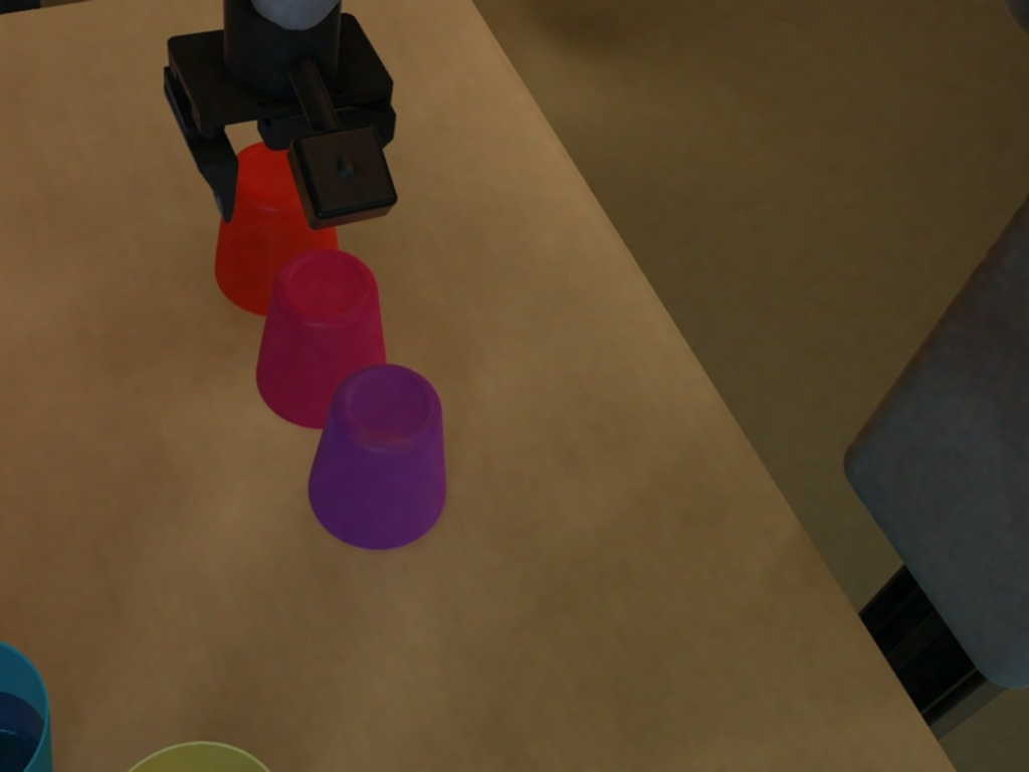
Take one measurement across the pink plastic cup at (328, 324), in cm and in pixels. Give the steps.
Actual span: about 10.5 cm
Endpoints: (308, 428), (343, 251)
Apparent span = sqrt((343 - 308)^2 + (428 - 251)^2) = 180 px
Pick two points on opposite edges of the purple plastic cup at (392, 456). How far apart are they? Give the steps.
Actual span: about 6.9 cm
Endpoints: (314, 456), (443, 456)
Apparent span = 443 - 314 = 129 px
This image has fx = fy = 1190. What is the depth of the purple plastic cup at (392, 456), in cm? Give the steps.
Distance from the camera = focal length * actual span / apparent span = 1190 * 6.9 / 129 = 63.7 cm
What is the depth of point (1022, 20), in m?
0.555
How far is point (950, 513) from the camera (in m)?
0.641
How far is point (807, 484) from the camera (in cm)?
162.2
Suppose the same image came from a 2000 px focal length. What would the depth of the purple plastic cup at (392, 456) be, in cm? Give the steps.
Distance from the camera = focal length * actual span / apparent span = 2000 * 6.9 / 129 = 107.0 cm
